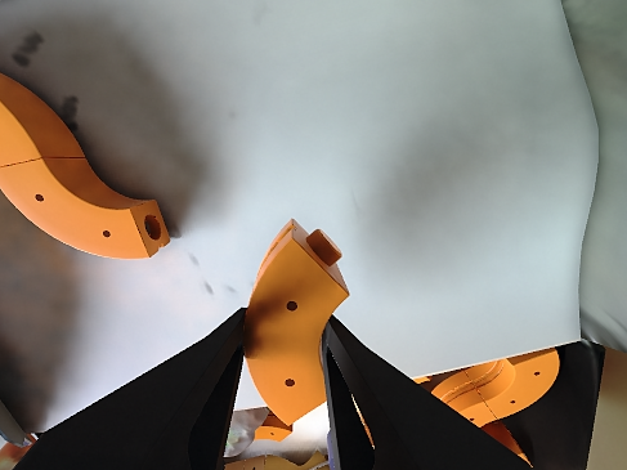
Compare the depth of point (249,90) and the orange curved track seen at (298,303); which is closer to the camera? The nearer to the camera, of point (249,90) and the orange curved track seen at (298,303), is the orange curved track seen at (298,303).
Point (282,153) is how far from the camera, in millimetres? The estimated depth of point (282,153) from the camera is 169 millimetres.
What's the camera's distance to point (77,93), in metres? The estimated depth of point (77,93) from the camera is 0.141 metres.
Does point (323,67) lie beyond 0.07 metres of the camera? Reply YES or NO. YES
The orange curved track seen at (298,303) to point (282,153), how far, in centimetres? The actual distance between the orange curved track seen at (298,303) and point (282,153) is close to 11.3 centimetres.
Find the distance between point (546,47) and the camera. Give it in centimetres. From the lens, point (546,47) is about 18.1 centimetres away.
